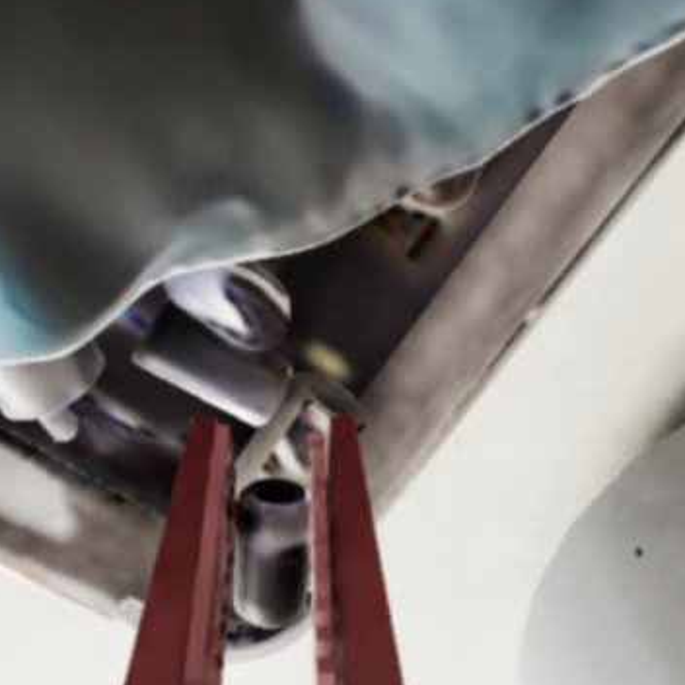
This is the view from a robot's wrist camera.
> Does pixel <117, 580> or the socket located at <275, 516> sit farther from the camera?
Pixel <117, 580>
> Is the gap between the camera and pixel <189, 127> smaller than 7 centimetres?
No
> Camera distance of pixel <364, 339>? A rough figure will do.
20 centimetres
> Tell me how far into the scene pixel <285, 320> sits, measured from the camera. A rough figure will do.
17 centimetres
